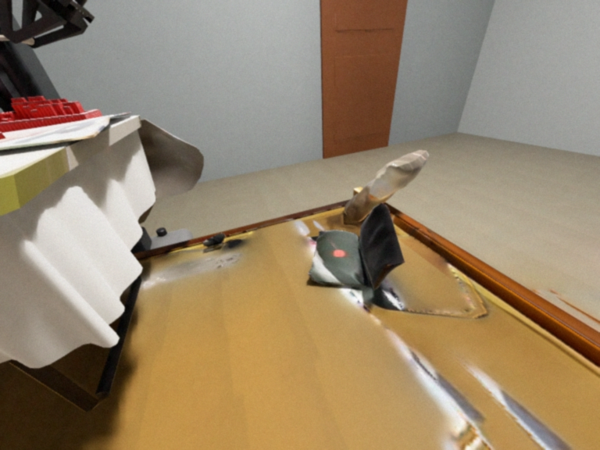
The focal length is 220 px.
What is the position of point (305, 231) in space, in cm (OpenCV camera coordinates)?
(1.6, 1.8, 60.4)

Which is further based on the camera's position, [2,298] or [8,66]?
[8,66]

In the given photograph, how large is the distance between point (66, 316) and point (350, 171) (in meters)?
2.096

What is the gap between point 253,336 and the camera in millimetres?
366

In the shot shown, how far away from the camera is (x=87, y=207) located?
215mm

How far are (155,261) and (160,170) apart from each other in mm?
219

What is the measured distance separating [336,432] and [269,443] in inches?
3.03

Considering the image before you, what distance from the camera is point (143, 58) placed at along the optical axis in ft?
5.226

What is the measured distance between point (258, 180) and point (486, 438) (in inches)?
78.97

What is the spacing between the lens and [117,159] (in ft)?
1.123

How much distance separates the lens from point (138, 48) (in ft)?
5.113

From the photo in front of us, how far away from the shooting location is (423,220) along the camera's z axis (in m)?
1.327

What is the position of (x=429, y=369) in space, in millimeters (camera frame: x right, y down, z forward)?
(177, 197, 307)

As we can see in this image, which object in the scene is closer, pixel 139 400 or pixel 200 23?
pixel 139 400

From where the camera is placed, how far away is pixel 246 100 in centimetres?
194.7

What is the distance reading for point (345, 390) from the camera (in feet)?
0.964

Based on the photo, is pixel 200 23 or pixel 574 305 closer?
pixel 574 305
